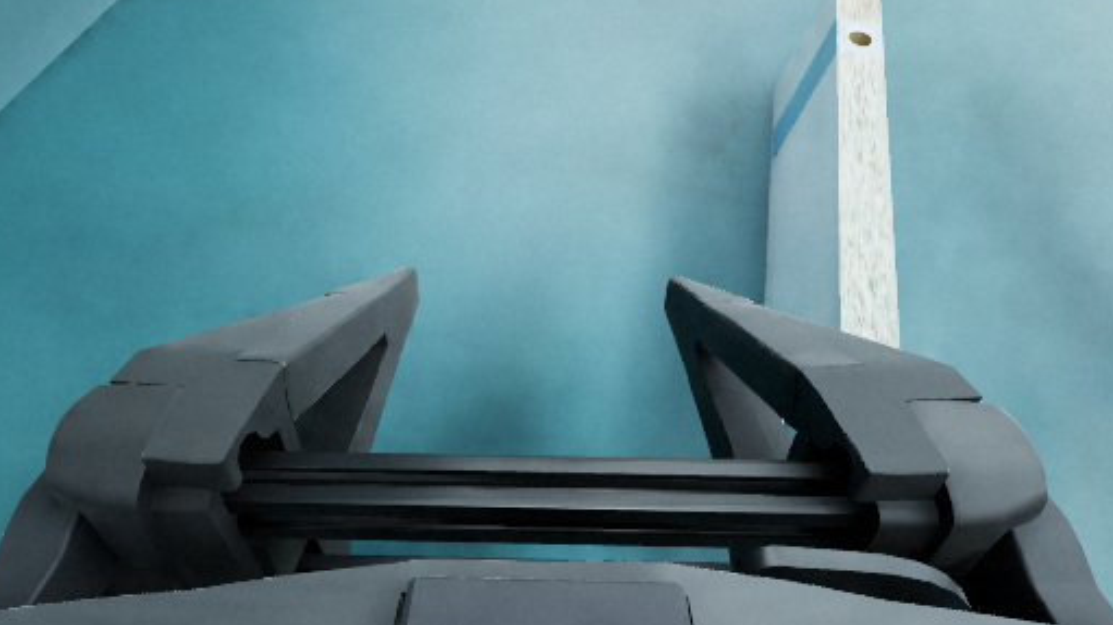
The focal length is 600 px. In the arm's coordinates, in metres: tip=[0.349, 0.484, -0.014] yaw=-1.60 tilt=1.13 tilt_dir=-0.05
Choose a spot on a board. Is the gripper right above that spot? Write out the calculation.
Board: pixel (833, 229)
Going straight down, the gripper lands at: (534, 362)
Offset right in the picture ≈ 0.084 m
Offset up in the picture ≈ 0.024 m
Picture right, in the arm's axes = (cos(yaw), sin(yaw)) = (cos(-1.60), sin(-1.60)) = (-0.029, -1.000)
Picture up, in the arm's axes = (-sin(yaw), cos(yaw)) = (1.000, -0.029)
Move = offset right × picture right + offset up × picture up = 0.084 × (-0.029, -1.000) + 0.024 × (1.000, -0.029) = (0.022, -0.085) m
Goal = tip + move = (0.349, 0.484) + (0.022, -0.085) = (0.371, 0.399) m
Distance to move = √(0.022² + (-0.085)²) = 0.088 m
Lined up (within 0.02 m)? 0.088 ≥ 0.02, so no
